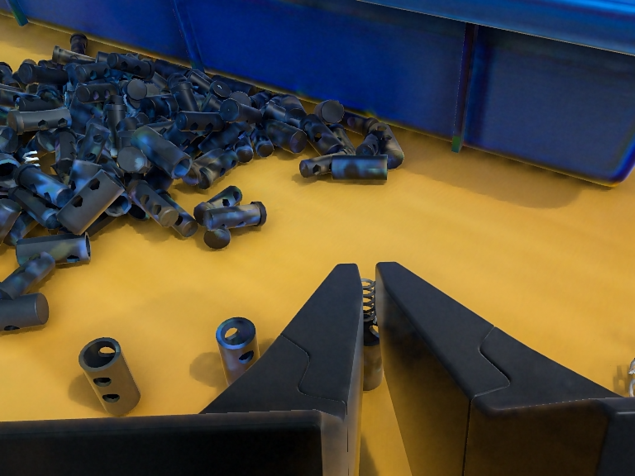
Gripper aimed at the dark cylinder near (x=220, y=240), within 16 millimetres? nope
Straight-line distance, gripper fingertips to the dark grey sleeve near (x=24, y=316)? roughly 87 millimetres
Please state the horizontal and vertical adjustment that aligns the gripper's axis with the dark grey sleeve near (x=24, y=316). left 82 millimetres, down 20 millimetres
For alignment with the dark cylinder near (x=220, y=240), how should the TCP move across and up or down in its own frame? left 36 millimetres, down 12 millimetres
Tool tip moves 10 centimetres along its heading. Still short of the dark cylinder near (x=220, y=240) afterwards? nope
